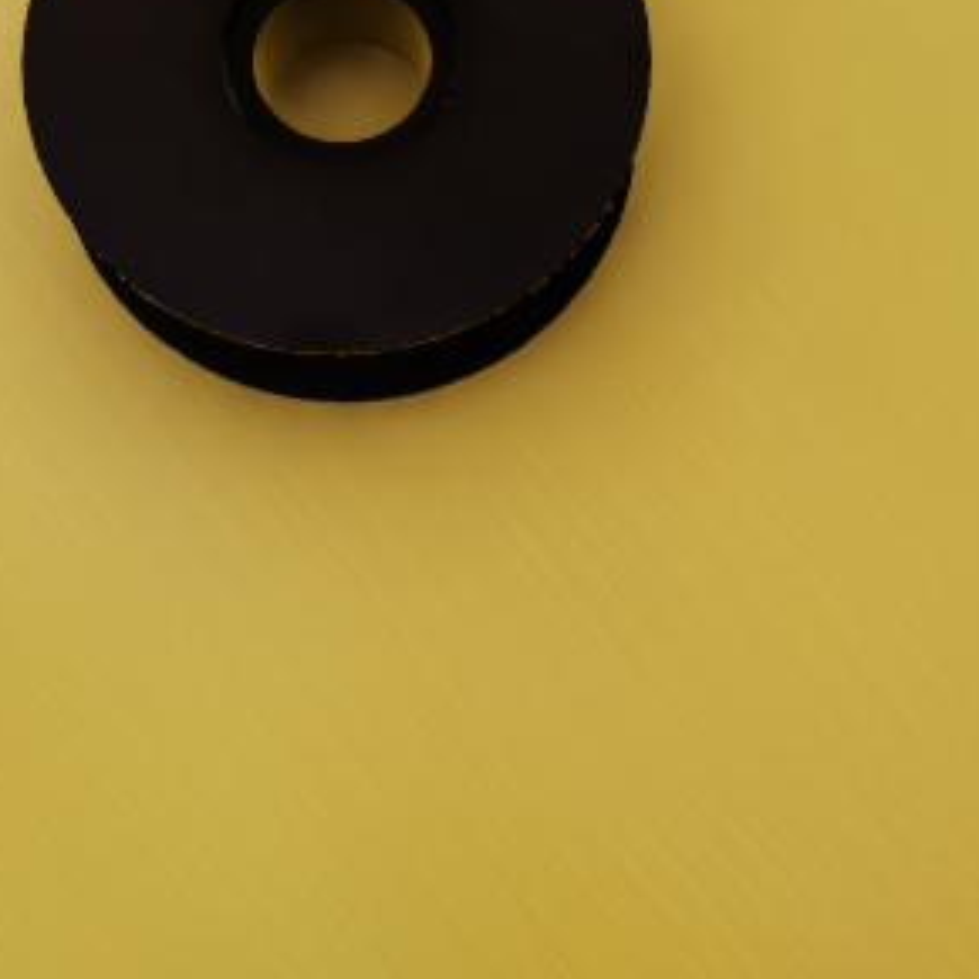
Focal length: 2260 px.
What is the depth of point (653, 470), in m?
0.762
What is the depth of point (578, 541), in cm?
75.2
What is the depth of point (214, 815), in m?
0.715
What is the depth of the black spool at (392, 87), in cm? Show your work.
Real size ~ 19.6 cm
Opposite edges: (23, 87), (650, 87)
Size in pixels = 650 - 23 = 627 px
Depth = focal length * real size / size in pixels = 2260 * 19.6 / 627 = 70.6 cm
